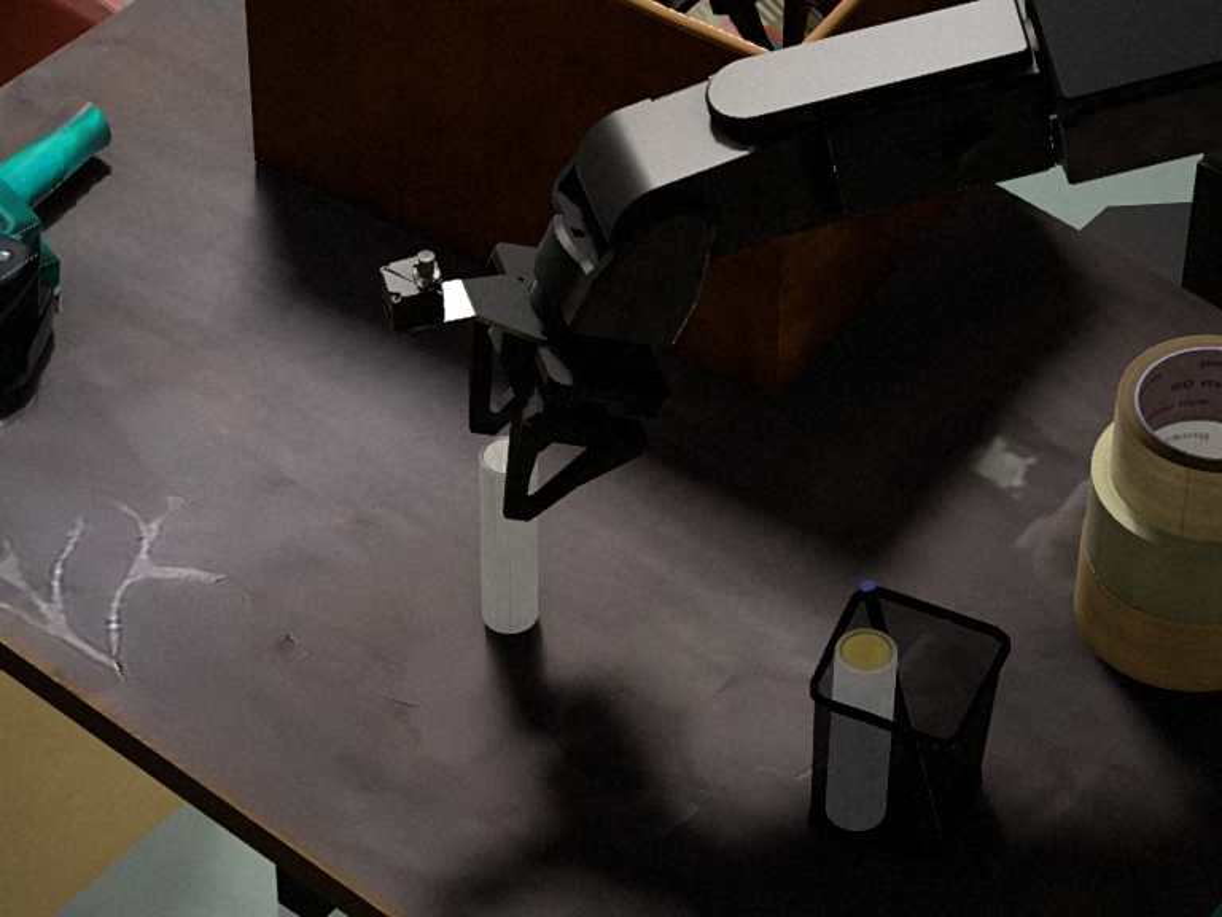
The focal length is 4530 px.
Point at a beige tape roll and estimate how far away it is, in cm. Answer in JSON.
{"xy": [1186, 484], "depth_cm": 215.6}
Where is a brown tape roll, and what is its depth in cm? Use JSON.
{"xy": [1101, 616], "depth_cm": 223.9}
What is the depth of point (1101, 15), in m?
2.038
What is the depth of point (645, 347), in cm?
215.3
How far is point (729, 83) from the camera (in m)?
2.082
